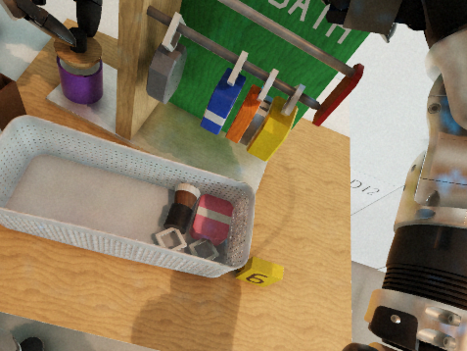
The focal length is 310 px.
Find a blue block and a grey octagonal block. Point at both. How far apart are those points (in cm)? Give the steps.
Blue block: at (222, 108), depth ≈ 26.6 cm
Grey octagonal block: at (160, 70), depth ≈ 26.1 cm
Offset in the image plane ≈ 6.2 cm
Depth offset = 26.6 - 26.1 = 0.5 cm
Total distance = sqrt(offset in the image plane^2 + depth offset^2) = sqrt(6.2^2 + 0.5^2) = 6.2 cm
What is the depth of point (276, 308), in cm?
35.0
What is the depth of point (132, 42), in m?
0.26
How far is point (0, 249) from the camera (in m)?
0.29
